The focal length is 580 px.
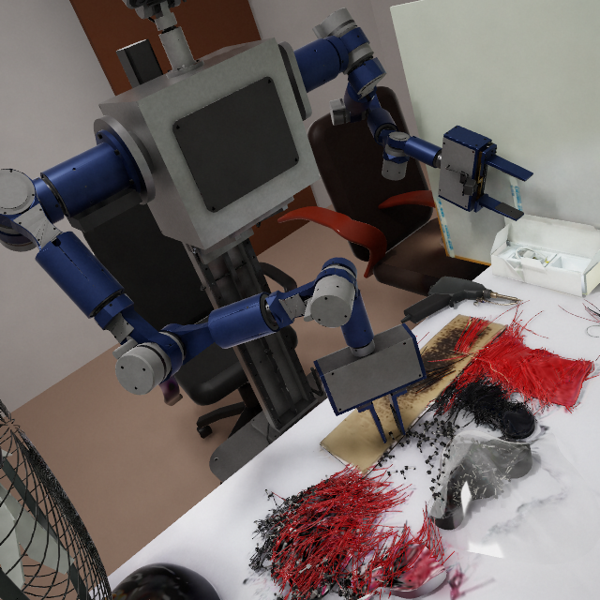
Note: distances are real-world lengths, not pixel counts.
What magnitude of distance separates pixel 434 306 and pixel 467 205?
0.219 meters

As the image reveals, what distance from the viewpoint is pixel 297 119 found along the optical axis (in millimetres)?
1067

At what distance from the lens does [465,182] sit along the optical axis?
1.143 metres

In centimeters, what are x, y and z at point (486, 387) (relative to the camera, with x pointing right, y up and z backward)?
(31.8, -15.0, -99.4)

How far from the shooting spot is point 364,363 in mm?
863

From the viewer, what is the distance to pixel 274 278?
1.905 meters

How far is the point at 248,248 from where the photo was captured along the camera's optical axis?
1.372 metres

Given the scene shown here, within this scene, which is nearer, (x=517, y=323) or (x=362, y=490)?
(x=362, y=490)

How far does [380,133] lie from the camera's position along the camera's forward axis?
138.2 cm

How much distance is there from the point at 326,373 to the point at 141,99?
0.502 metres

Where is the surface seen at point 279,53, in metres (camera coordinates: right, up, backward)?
(-0.035, 0.428, -1.014)

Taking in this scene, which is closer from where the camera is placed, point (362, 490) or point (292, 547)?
point (292, 547)

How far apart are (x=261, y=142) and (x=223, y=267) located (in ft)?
1.390

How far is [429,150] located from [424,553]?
79.2 cm

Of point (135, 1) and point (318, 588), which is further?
point (135, 1)

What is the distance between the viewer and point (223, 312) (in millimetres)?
830

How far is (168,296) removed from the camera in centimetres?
210.3
